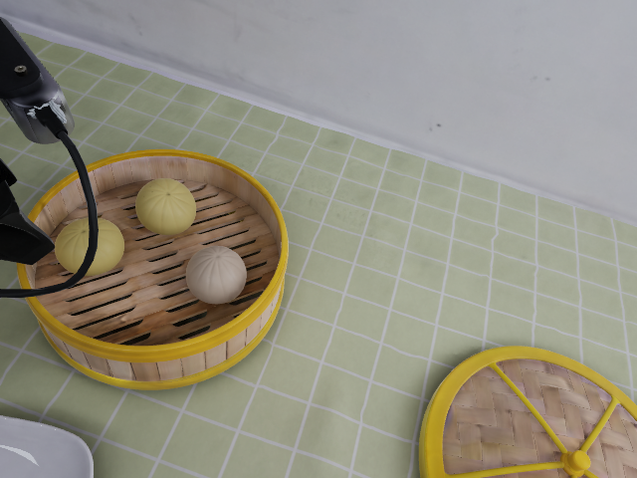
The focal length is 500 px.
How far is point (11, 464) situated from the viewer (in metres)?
0.35

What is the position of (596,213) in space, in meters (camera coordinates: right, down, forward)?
(0.345, -0.031, 0.623)

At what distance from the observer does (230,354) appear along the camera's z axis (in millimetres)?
415

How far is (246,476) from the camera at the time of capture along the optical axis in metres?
0.38

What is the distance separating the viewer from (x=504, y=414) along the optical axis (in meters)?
0.41

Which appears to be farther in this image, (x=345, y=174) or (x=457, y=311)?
(x=345, y=174)

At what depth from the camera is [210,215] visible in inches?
19.55

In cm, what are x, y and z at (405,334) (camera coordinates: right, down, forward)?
(8.3, 9.0, 47.7)

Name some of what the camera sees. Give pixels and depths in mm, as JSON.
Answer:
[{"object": "bamboo steamer basket", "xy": [124, 362], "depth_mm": 372}, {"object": "yellow steamed bun", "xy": [162, 207], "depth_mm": 449}]

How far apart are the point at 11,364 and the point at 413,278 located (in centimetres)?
36.8

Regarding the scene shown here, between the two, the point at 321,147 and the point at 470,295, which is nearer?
the point at 470,295

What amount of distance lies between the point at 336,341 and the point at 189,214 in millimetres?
179

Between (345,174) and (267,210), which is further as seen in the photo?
(345,174)

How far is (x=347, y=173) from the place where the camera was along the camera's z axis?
0.60 meters

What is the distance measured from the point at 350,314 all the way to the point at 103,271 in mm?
225

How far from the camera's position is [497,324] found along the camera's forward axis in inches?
19.66

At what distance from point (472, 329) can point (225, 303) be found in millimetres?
240

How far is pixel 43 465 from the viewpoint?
0.35 m
